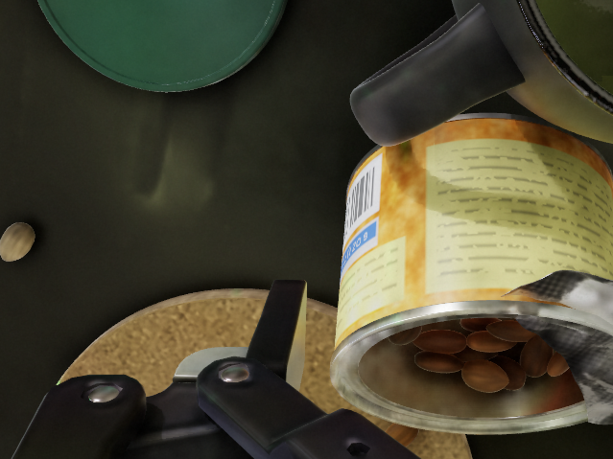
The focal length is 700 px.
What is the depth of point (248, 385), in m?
0.106
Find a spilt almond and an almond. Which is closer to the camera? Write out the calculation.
Spilt almond: at (10, 243), depth ≈ 25.8 cm
Almond: at (479, 373), depth ≈ 22.5 cm
Depths: 22.5 < 25.8
Closer to the camera: almond
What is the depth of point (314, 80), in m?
0.244
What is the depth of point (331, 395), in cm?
26.7
